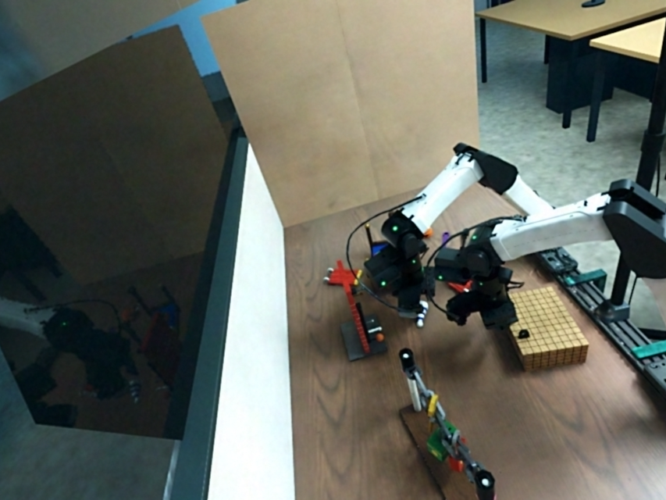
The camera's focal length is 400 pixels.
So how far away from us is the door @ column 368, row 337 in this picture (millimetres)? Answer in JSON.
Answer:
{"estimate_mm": 995}
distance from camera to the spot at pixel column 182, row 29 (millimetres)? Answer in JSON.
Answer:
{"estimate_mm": 1090}
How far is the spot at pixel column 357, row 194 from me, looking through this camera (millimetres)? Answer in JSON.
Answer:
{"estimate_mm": 1579}
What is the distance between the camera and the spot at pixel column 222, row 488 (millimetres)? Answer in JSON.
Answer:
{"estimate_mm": 520}
